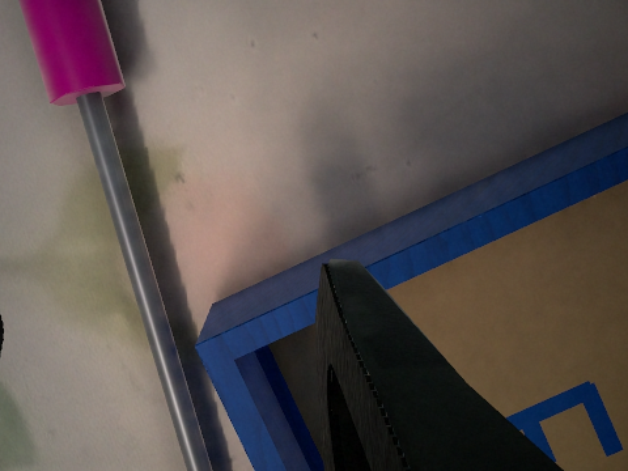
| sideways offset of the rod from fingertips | left by 3 centimeters |
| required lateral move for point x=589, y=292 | right |
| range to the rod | 16 centimeters |
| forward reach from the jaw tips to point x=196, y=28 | 10 centimeters |
